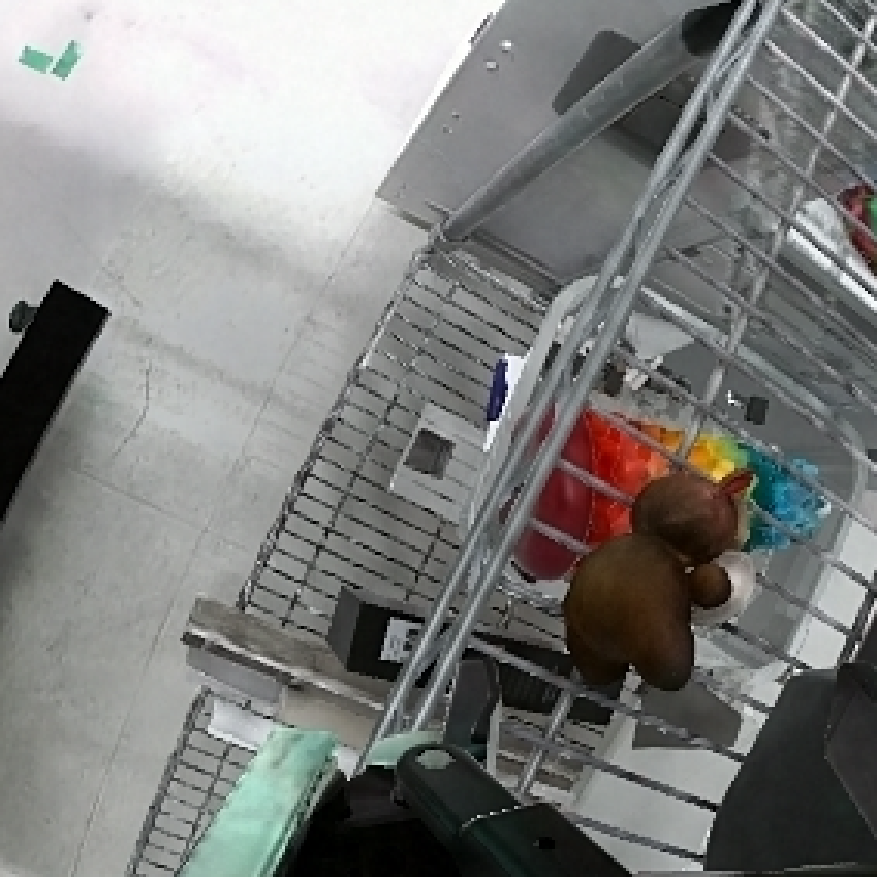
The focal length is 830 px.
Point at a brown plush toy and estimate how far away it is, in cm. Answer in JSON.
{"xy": [649, 608], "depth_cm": 21.2}
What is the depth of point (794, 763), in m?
0.26
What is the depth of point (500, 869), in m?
0.09
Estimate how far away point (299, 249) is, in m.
0.89
